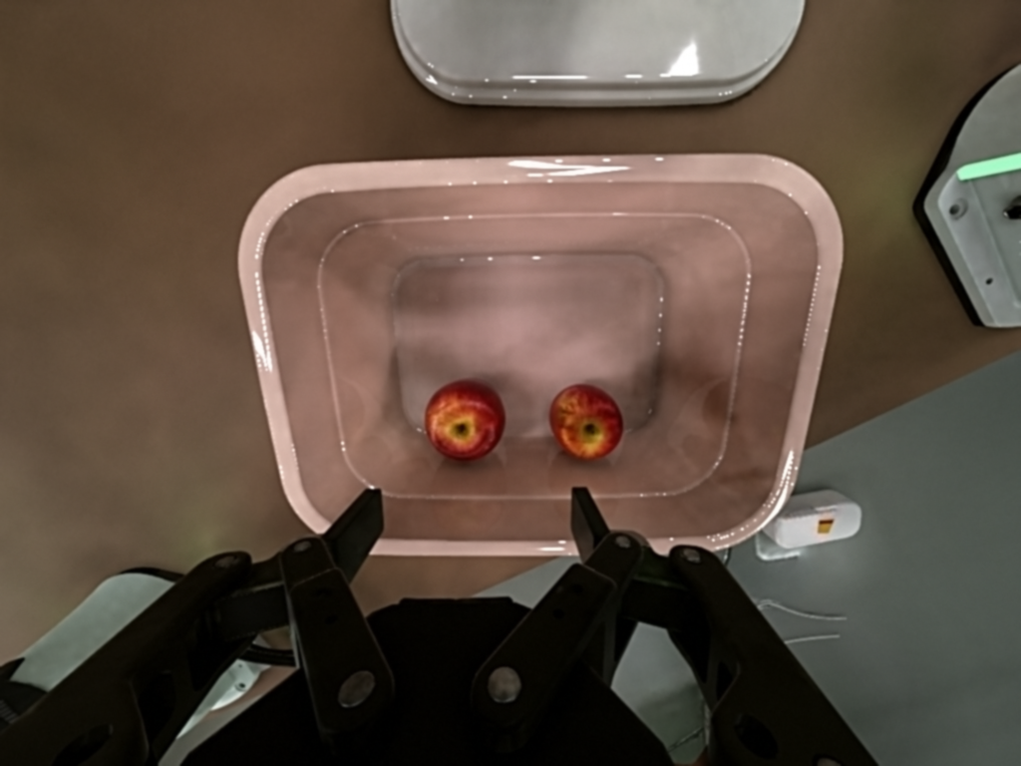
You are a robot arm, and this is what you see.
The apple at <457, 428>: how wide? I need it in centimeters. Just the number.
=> 7.1
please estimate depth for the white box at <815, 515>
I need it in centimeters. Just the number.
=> 107.9
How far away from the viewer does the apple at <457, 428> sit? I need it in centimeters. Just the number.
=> 28.1
